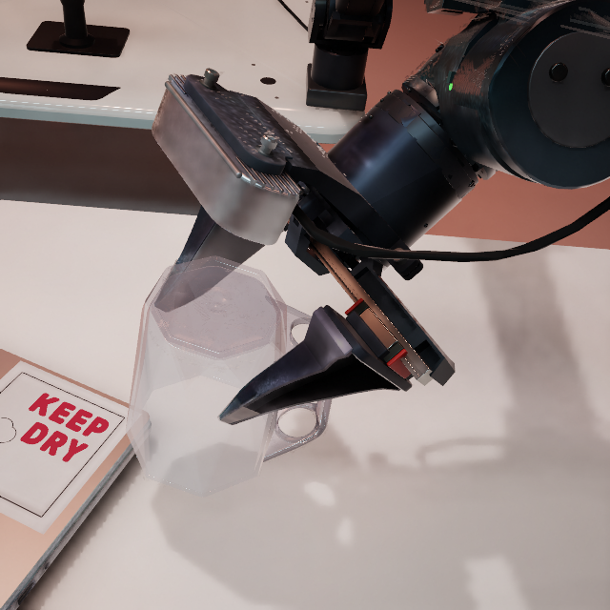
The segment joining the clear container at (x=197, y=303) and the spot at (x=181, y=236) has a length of 294 mm.
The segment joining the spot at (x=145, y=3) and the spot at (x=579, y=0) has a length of 890 mm.
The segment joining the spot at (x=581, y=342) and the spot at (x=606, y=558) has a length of 188 mm.
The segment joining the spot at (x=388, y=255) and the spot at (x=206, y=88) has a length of 92 mm.
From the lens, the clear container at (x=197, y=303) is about 322 mm away.
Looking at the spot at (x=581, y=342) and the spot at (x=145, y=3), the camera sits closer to the spot at (x=581, y=342).
